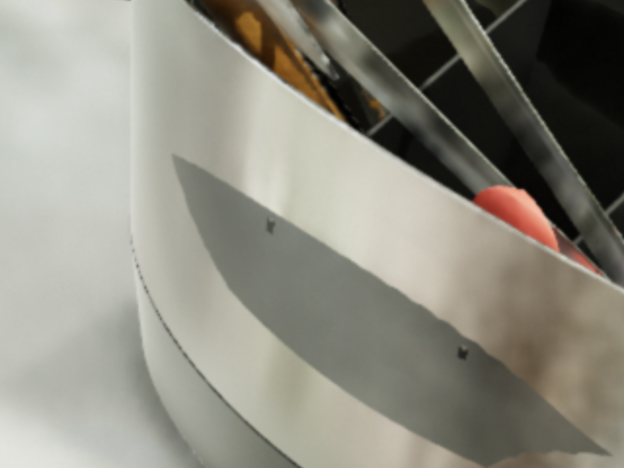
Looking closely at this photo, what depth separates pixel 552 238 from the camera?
2.190ft

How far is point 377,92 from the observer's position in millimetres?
726

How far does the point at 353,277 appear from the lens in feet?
2.314

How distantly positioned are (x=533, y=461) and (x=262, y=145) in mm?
93

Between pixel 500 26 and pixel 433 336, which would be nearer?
pixel 433 336

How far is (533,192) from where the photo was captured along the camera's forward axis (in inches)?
32.54

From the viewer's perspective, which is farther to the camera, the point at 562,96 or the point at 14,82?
the point at 14,82

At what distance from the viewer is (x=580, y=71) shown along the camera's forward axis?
79.5cm

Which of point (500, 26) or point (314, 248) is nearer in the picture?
point (314, 248)

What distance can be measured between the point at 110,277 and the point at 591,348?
0.204 meters

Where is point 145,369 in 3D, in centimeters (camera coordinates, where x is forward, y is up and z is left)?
(83.0, -3.5, 4.3)

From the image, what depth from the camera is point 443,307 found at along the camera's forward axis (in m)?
0.693

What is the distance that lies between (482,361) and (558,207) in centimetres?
13.4

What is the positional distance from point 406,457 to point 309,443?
30 mm

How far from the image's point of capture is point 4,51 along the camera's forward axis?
898mm

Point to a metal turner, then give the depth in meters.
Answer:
(293, 22), 0.655 meters

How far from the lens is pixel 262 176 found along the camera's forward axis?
71.0 centimetres

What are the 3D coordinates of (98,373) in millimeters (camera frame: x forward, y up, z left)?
(827, -36, 55)
